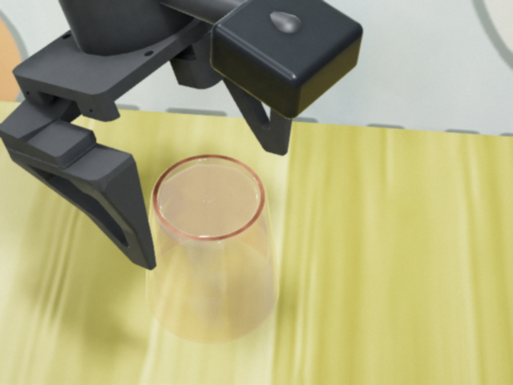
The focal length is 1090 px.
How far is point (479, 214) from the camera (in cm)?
61.8
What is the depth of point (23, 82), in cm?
45.5
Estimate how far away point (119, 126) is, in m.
0.660
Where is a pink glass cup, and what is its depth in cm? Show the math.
Pixel: (219, 297)
Edges: (212, 155), (212, 344)
Span in the image = 344 − 155 = 189 px
Actual span ≈ 9.8 cm
Depth = focal length × actual span ÷ span in the image = 1090 × 9.8 ÷ 189 = 56.5 cm
